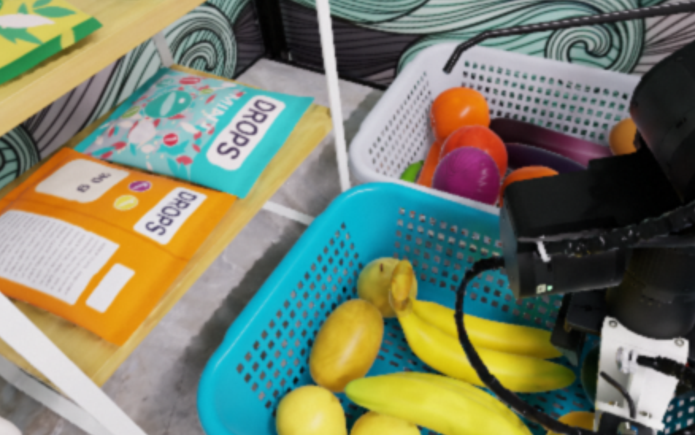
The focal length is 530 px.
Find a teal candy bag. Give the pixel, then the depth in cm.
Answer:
(172, 142), 42.8 cm

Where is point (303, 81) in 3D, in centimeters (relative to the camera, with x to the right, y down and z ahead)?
(-6.5, -20.7, 81.7)

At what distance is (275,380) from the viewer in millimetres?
437

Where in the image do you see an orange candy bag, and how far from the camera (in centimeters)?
[105, 270], 34.9 centimeters

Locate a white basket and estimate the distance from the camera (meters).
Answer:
[437,53], 0.655 meters

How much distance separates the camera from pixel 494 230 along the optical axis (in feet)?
1.499

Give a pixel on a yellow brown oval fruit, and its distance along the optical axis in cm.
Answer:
(349, 323), 45.1 cm

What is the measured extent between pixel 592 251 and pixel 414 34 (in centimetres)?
60.3

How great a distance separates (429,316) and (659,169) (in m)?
0.229

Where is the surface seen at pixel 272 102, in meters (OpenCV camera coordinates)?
(-0.064, -0.099, 0.462)

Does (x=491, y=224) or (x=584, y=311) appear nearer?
(x=584, y=311)

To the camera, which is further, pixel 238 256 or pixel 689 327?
pixel 238 256

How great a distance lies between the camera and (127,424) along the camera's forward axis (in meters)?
0.352

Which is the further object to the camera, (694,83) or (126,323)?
(126,323)

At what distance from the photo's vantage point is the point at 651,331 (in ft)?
1.091

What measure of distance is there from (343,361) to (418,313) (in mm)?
74

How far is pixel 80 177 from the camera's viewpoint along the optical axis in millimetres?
407

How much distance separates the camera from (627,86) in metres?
0.584

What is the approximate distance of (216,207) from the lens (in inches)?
15.49

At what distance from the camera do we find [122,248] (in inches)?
14.15

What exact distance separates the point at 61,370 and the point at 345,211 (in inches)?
10.39
